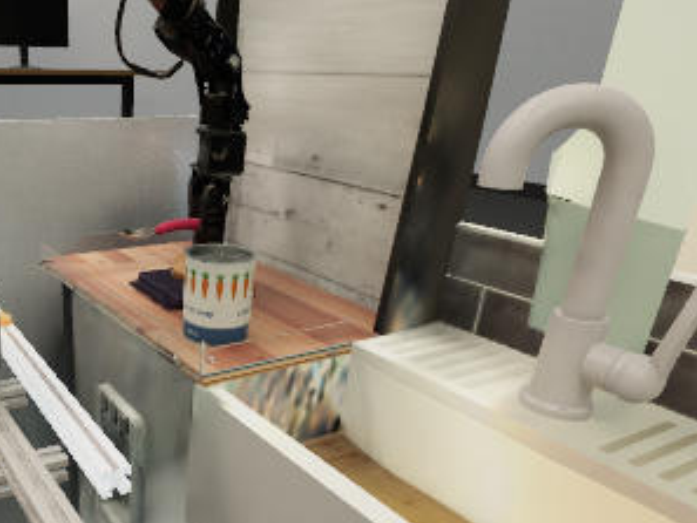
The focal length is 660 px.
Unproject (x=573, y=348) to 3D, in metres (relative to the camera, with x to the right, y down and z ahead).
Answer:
(0.146, 0.066, 0.527)

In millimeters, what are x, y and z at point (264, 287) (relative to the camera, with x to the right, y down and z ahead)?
(-98, 31, 760)

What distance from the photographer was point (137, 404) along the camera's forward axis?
64.1 centimetres

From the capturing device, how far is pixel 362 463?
613mm

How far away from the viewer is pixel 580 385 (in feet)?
1.75

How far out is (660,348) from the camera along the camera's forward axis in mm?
500

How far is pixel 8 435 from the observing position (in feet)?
1.28

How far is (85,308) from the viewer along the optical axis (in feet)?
2.38

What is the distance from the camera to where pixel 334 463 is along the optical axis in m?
0.60

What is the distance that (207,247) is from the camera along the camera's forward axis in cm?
60.8

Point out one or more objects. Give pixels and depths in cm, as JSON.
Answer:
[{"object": "tap spout", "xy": [599, 242], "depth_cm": 51.4}, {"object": "soup can", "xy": [212, 322], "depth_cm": 56.9}, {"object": "tap lever", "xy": [623, 381], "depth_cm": 50.4}]
